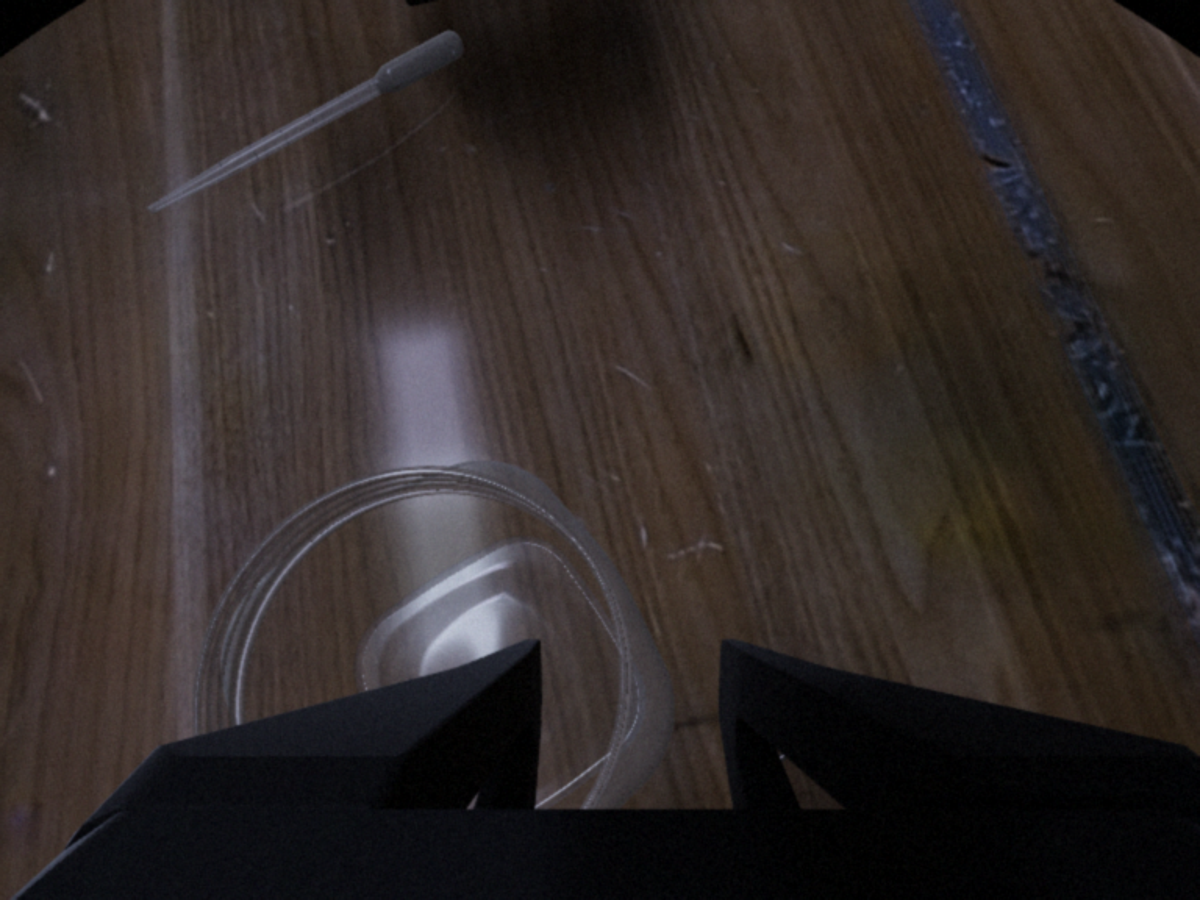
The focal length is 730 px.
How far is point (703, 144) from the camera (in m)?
0.323
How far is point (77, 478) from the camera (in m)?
0.275
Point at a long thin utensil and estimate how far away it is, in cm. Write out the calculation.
Position in the image: (424, 63)
Endpoints: (148, 210), (460, 40)
Size in pixels = √((460 - 148)² + (210 - 40)²) = 355 px
Physical size ≈ 15.3 cm
Distance from the camera = focal length · physical size / size in pixels = 730 · 15.3 / 355 = 31.5 cm
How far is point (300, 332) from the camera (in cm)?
29.4
